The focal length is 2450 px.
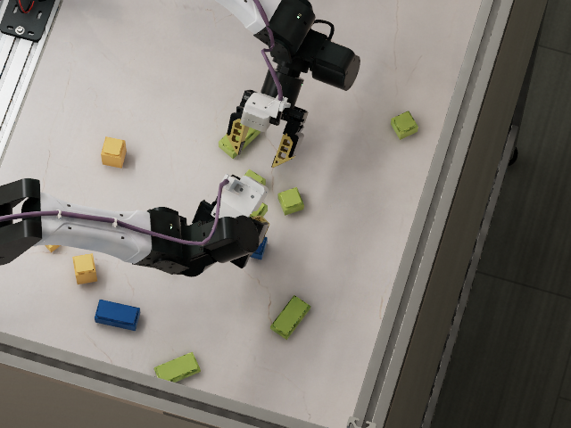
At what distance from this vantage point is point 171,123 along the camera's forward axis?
3.88 m

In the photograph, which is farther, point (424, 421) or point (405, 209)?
point (424, 421)

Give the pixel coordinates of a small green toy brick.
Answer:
(295,201)

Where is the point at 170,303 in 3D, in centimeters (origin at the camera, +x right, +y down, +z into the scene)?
(-17.6, 13.8, 375.8)

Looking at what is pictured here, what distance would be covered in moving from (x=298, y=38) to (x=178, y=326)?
481 mm

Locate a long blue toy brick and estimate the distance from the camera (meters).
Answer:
[107, 311], 3.726 meters

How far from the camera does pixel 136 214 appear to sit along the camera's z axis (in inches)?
137.17

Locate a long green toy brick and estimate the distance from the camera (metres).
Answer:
[291, 312], 3.737 metres

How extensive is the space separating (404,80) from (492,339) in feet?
2.72

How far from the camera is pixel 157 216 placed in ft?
11.50

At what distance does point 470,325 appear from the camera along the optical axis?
15.059 feet

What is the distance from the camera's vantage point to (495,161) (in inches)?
147.60

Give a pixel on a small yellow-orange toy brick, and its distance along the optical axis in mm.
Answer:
(111, 155), 3813 mm

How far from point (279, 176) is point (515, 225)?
94.5 cm

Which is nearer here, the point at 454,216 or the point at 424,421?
the point at 454,216

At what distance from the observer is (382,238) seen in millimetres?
3803

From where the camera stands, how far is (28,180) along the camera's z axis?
133.76 inches

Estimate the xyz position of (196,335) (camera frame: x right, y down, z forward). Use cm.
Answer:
(-13.6, 18.6, 373.7)

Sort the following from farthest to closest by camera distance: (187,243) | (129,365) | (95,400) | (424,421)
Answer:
(424,421) → (129,365) → (187,243) → (95,400)

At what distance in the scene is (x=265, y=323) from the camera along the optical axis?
12.290 ft

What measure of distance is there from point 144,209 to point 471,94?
106.3 centimetres
